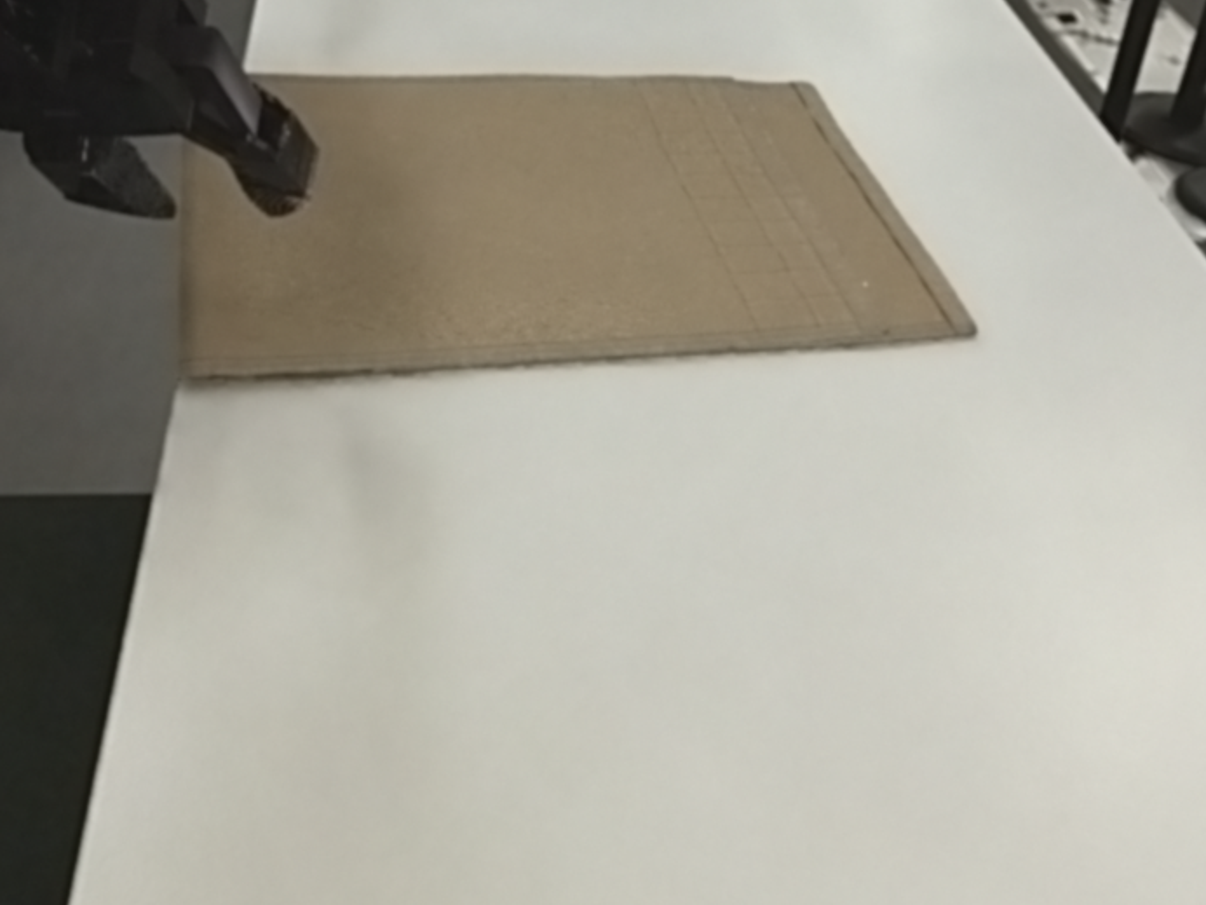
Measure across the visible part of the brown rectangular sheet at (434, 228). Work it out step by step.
Real size ≈ 41.9 cm
Edge pixels: (178, 228), (911, 228)
Size in the image = 911 - 178 = 733 px
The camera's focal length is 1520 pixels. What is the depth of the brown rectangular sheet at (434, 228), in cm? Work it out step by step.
Distance from the camera = focal length * real size / size in the image = 1520 * 41.9 / 733 = 86.9 cm
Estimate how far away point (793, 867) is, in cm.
54.5
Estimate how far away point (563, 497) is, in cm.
69.2
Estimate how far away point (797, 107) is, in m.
1.057
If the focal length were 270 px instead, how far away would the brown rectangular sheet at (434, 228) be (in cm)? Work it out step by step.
Distance from the camera = focal length * real size / size in the image = 270 * 41.9 / 733 = 15.4 cm
